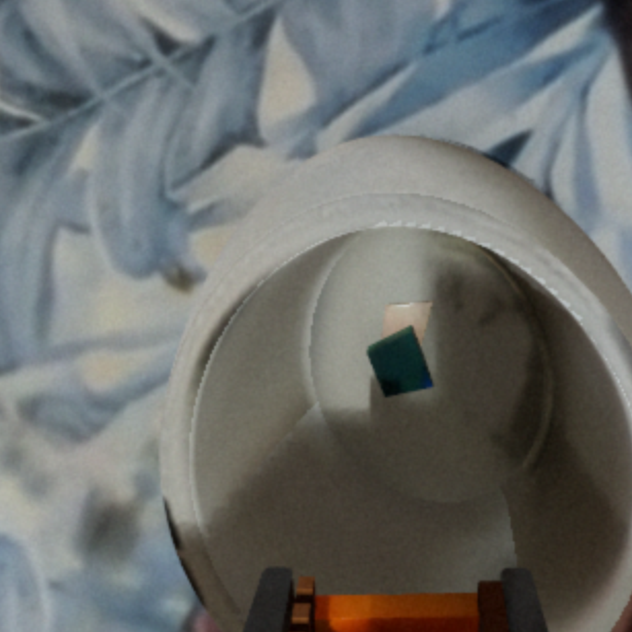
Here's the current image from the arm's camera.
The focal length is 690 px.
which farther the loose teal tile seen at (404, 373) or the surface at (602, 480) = loose teal tile seen at (404, 373)
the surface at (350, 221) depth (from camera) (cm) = 11.5
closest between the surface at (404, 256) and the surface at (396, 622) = surface at (396, 622)
